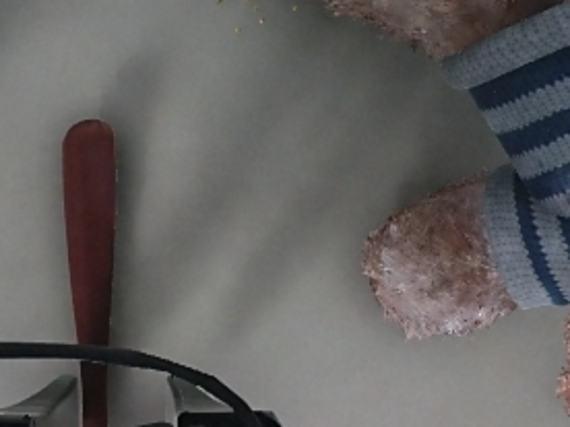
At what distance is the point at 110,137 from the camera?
183mm

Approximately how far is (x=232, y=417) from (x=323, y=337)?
0.099m

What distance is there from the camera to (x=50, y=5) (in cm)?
18.2

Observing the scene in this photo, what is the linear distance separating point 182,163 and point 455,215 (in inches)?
3.39

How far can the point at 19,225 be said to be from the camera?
0.187 m

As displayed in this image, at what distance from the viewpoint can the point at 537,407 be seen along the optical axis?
0.882 ft

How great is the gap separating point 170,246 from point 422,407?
121 millimetres

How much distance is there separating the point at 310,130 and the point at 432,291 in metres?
0.066

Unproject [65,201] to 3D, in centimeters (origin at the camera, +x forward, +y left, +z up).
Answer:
(18.4, 6.5, 0.4)

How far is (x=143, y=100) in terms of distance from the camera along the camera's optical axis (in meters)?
0.196

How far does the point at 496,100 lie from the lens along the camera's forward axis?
16.4 centimetres

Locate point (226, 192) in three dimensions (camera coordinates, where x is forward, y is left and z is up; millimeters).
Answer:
(208, 19, 7)

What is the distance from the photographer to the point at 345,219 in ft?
0.734

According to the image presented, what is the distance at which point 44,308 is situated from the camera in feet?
0.633

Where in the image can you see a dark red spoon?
[87,248]
